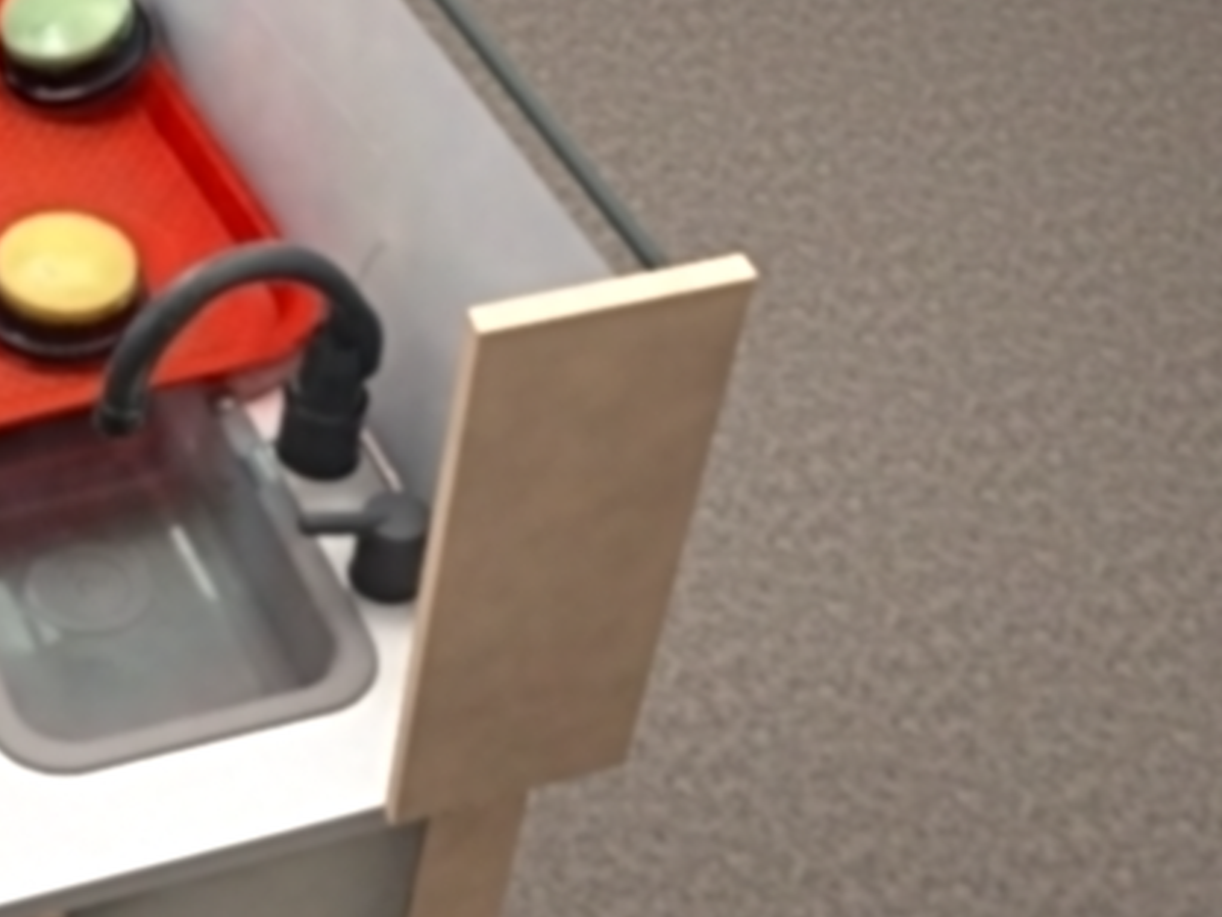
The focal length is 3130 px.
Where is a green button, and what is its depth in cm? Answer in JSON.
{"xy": [77, 63], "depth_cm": 168.2}
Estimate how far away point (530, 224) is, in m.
1.360
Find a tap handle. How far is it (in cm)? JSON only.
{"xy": [371, 571], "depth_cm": 144.2}
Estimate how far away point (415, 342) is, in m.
1.492
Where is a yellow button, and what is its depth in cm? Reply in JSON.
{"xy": [33, 268], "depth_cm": 154.0}
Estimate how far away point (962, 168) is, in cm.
298.0
